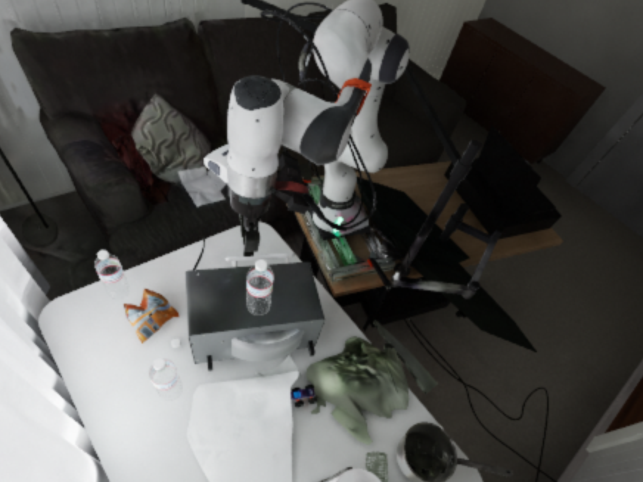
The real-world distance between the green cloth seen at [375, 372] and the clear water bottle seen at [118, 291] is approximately 80.9 cm.
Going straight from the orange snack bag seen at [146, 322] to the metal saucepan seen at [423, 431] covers 86.7 cm.
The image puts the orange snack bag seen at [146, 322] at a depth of 109.6 cm.
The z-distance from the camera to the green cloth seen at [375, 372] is 110.7 cm.
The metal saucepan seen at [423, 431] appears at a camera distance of 103.4 cm.
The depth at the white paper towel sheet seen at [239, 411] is 101.0 cm.
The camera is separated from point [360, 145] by 116.6 cm.
